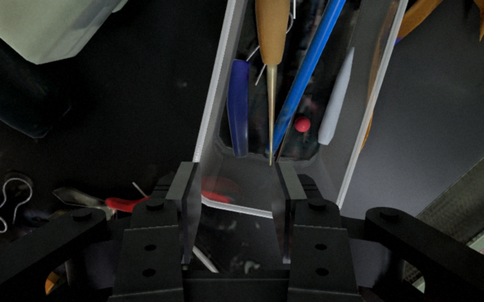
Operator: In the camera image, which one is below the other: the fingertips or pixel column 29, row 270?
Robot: pixel column 29, row 270
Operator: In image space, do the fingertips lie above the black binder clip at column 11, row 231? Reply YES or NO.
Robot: YES
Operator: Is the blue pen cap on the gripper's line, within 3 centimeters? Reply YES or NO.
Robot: YES
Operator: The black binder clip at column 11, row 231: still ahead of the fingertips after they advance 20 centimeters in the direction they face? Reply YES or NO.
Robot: NO
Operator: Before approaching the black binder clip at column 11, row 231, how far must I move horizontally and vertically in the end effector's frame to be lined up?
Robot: left 14.5 centimeters, then down 6.9 centimeters
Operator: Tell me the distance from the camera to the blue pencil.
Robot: 20.4 centimeters
